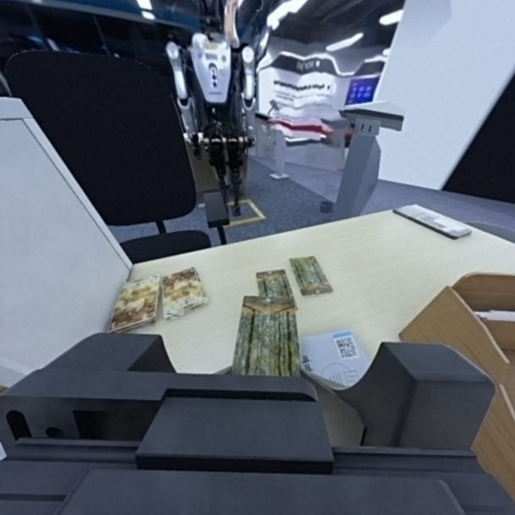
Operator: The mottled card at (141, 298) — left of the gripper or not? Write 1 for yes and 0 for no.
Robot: 1
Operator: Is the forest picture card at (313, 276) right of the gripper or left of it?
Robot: Right!
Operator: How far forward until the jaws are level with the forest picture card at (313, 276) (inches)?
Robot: 6.6 inches from the fingertips.
